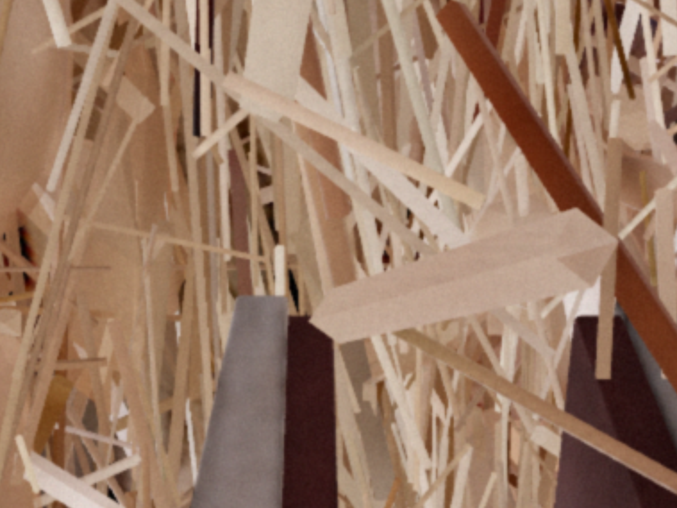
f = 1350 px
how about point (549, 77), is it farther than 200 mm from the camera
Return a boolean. false
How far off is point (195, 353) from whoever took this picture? 149 mm
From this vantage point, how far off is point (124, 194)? 139 mm
